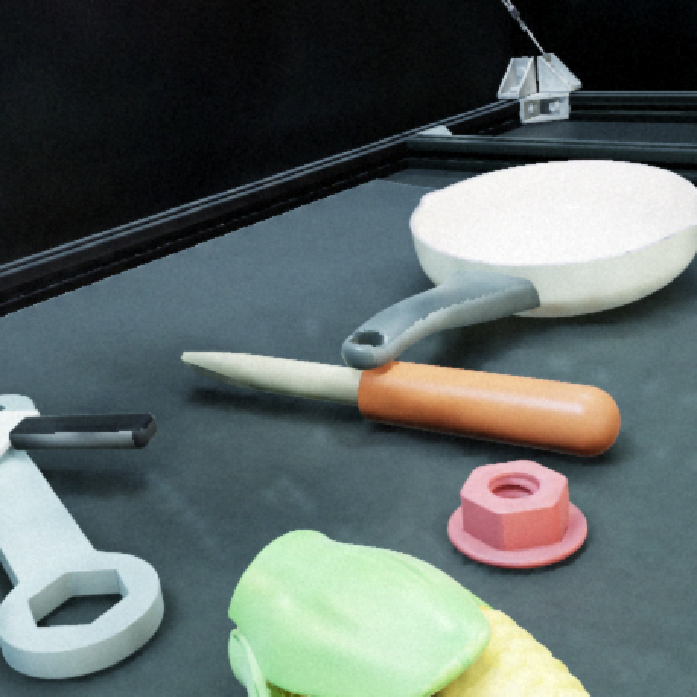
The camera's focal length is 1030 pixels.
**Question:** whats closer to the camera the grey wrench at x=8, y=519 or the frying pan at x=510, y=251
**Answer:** The grey wrench.

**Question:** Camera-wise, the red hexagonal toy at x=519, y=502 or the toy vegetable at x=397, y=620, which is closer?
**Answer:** The toy vegetable.

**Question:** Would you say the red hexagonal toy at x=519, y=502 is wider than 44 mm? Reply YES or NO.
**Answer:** NO.

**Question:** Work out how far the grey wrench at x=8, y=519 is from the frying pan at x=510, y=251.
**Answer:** 262 mm.

